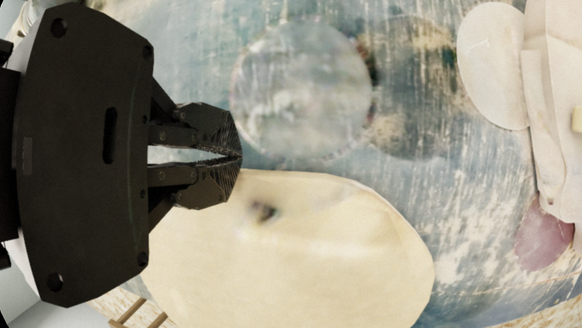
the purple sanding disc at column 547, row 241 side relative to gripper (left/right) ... Right
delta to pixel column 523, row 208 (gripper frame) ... 28.6 cm to the right, 5.5 cm down and 2.4 cm forward
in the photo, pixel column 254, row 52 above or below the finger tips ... Above
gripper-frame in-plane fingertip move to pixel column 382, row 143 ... 12.3 cm to the right and 1.1 cm up
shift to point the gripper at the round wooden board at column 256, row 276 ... 0.8 cm to the right and 11.6 cm down
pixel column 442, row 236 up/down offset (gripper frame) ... 7.7 cm down
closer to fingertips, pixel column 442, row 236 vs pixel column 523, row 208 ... Pixel column 442, row 236
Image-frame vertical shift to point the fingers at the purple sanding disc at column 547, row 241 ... Down
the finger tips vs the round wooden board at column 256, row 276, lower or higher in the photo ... Higher
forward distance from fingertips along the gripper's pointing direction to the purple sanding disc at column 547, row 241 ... 3.0 cm
